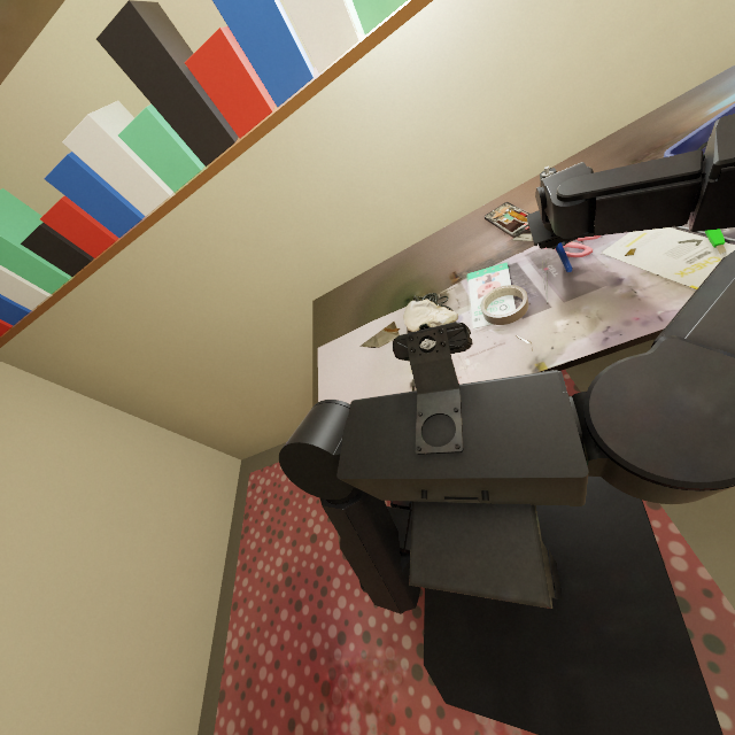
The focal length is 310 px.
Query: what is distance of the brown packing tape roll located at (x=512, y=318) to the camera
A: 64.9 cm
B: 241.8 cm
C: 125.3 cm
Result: A
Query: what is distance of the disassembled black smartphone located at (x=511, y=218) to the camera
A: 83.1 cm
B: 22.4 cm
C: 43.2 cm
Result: A
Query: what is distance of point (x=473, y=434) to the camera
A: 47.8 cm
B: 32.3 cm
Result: B
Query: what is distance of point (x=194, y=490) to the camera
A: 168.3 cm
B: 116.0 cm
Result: A
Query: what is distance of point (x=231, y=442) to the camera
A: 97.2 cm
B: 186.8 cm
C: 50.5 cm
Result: B
